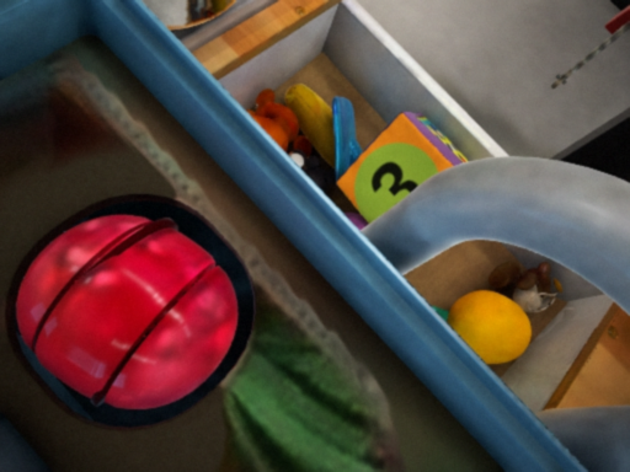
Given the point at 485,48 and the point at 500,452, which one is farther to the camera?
the point at 485,48

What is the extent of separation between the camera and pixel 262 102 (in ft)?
1.26

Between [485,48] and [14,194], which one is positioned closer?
[14,194]

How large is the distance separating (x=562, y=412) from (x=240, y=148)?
0.13m

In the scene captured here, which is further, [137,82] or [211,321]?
[137,82]

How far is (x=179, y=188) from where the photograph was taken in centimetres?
13.3

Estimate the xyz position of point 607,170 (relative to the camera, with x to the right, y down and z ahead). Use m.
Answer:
(0.406, -0.092, 0.623)

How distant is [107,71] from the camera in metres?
0.14

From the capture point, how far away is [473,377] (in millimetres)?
117

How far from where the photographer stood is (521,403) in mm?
111

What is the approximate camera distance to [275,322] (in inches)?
5.03

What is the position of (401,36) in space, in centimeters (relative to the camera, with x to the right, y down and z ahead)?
(21.8, -50.2, 112.3)

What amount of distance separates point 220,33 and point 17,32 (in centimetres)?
21.8

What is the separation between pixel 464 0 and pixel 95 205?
1336 millimetres

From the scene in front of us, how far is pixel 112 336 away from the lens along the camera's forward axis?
0.10 meters

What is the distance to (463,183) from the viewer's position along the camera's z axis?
102 mm

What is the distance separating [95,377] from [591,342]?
341mm

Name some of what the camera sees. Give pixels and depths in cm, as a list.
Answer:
- brown toy (533, 294): 37.4 cm
- red toy (111, 334): 10.2 cm
